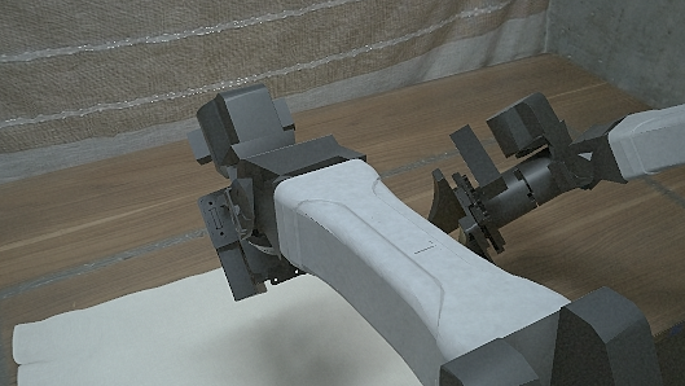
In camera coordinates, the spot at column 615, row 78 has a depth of 1442mm.
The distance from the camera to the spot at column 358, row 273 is 346mm.
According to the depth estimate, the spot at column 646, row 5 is 1331mm from the camera.
